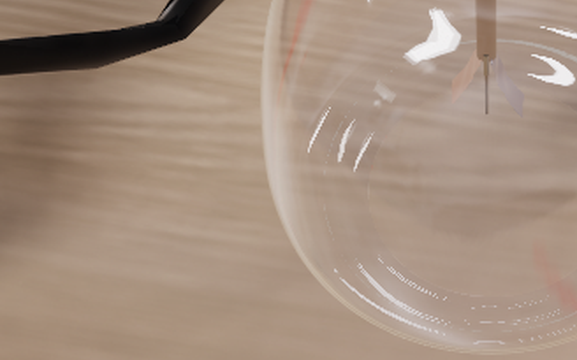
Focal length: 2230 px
what is distance of the point at x=164, y=25 to the camera
In cm, please. around 35.7 cm
How far is the point at x=27, y=185 from me, looking through this camera? In cm, please. around 51.1 cm
In the actual world, the point at x=136, y=93 is how far from the point at x=25, y=129? In cm, please. around 2.7 cm
Looking at this photo, what's the depth of the point at x=203, y=194? In cm, please. around 50.6 cm
camera to the point at x=76, y=199 distance pls
In cm, please. around 50.8 cm
